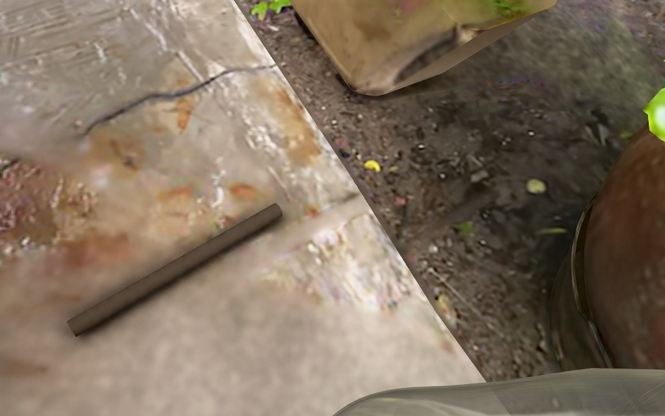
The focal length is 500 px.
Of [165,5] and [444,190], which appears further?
[444,190]

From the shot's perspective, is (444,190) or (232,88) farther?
(444,190)

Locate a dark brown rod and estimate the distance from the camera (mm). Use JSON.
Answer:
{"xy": [252, 225], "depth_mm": 308}

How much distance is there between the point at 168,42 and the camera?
360 mm

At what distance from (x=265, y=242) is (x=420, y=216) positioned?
0.615ft

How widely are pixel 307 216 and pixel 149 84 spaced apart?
5.55 inches

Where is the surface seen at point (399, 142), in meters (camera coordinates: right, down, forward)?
(0.065, -0.064, 0.488)

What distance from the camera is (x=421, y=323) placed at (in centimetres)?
32.5

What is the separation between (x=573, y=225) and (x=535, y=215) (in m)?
0.041

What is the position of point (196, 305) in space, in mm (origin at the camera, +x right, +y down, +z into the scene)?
(-79, 57, 291)

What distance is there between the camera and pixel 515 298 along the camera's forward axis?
0.445 metres

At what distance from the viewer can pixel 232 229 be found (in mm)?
304

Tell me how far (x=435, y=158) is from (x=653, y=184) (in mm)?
225

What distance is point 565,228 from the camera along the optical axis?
487 mm

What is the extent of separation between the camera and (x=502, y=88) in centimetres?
55.5

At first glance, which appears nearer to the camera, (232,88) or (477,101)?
(232,88)

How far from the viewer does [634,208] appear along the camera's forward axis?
289mm

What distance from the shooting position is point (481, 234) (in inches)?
18.33
